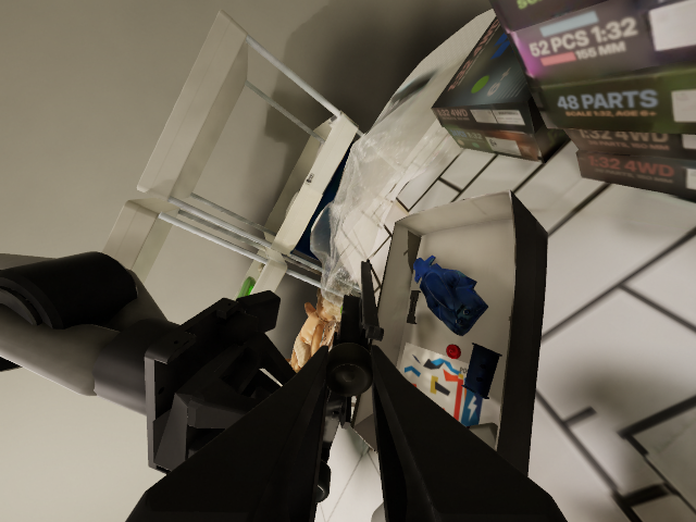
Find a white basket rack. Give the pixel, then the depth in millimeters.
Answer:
(238, 249), 470 millimeters

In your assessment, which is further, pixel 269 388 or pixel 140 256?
pixel 140 256

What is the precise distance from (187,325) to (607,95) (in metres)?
0.287

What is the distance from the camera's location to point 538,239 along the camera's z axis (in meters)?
0.208

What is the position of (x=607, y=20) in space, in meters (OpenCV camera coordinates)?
(0.123, -0.114, 0.111)

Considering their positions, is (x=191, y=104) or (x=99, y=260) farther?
(x=191, y=104)

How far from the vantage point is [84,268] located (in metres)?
0.159

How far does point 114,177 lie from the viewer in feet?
2.173

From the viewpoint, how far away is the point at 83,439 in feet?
3.293

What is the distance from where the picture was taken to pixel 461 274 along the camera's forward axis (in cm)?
24.5

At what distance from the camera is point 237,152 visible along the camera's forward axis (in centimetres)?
72.5

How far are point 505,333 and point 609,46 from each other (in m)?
0.191

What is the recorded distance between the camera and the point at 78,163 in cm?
62.8

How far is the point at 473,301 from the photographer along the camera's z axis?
8.65 inches

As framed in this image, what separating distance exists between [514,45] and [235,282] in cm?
95.4

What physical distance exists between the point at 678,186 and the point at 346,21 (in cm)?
84.3

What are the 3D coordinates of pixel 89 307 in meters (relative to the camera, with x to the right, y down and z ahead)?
(-0.170, 0.030, 0.154)

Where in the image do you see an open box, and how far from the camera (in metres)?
[494,245], 0.232 metres

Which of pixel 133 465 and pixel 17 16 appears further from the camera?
pixel 133 465
